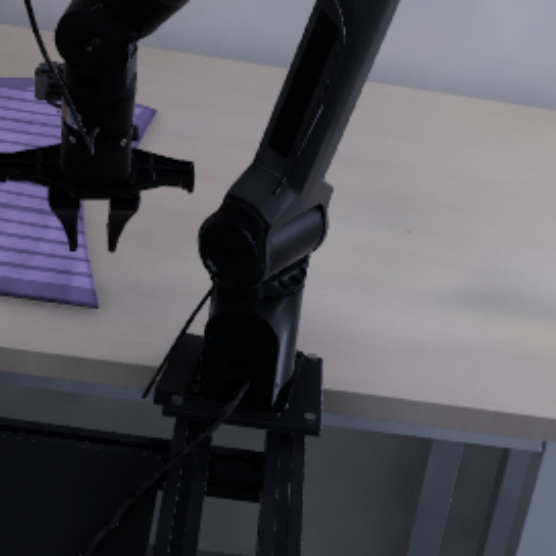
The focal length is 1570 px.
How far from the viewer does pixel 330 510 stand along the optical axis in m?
2.258

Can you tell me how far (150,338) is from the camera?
4.462 feet

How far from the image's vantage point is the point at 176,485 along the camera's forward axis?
1.146m

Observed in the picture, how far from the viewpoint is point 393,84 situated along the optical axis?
1938 mm

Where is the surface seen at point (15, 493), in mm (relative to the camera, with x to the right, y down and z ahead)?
(-190, 157, 1152)

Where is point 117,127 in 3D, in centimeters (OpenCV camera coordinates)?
(-12.6, -11.8, 128.0)

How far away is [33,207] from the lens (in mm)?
1525

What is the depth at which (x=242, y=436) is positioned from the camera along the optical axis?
2200 millimetres

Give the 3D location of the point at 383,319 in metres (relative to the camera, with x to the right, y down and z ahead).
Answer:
(0.096, 0.038, 1.441)

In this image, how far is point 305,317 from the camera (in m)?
1.425

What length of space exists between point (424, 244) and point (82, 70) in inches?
18.62

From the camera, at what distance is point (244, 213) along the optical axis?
1160 mm

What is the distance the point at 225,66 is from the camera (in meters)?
1.910
